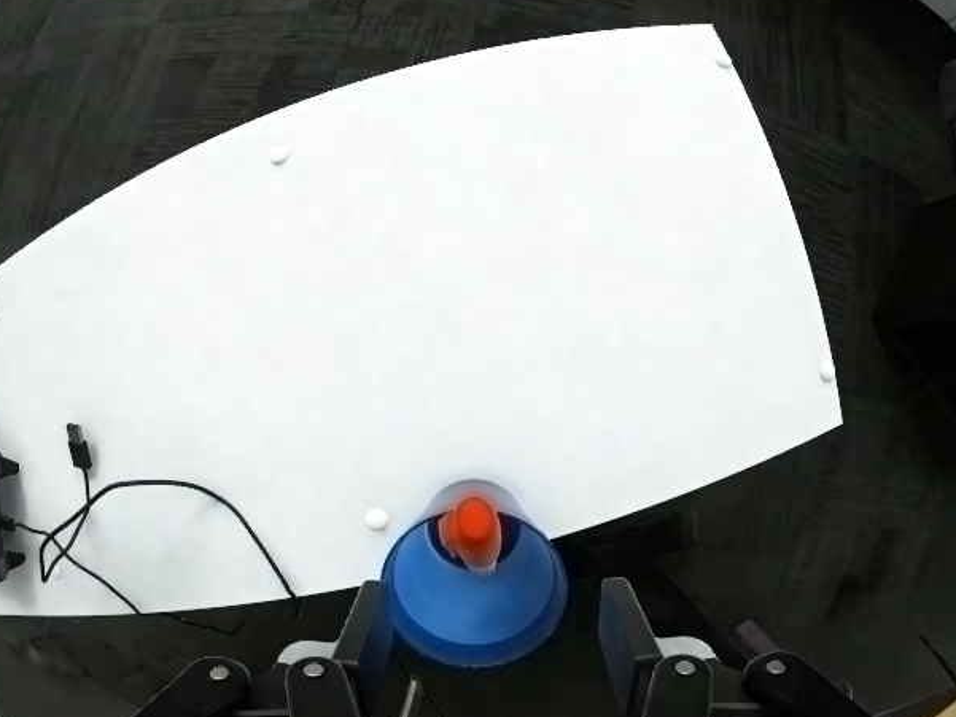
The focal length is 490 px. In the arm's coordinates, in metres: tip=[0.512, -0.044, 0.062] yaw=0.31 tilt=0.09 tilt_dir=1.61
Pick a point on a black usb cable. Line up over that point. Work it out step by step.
Black usb cable: at (77, 434)
Going straight down, the gripper lands at: (492, 557)
Gap right in the image ≈ -0.276 m
Gap up in the image ≈ 0.018 m
Image right, in the arm's axes = (cos(yaw), sin(yaw)) = (cos(0.31), sin(0.31)) = (0.952, 0.305)
Image up, in the arm's axes = (-sin(yaw), cos(yaw)) = (-0.305, 0.952)
Move = gap right · image right + gap up · image up = -0.276 · (0.952, 0.305) + 0.018 · (-0.305, 0.952) = (-0.268, -0.067) m
Goal = tip + move = (0.512, -0.044) + (-0.268, -0.067) = (0.244, -0.111) m
Length of the move = √((-0.268)² + (-0.067)²) = 0.276 m
Lined up to begin with (within 0.02 m)? 0.276 ≥ 0.02, so no
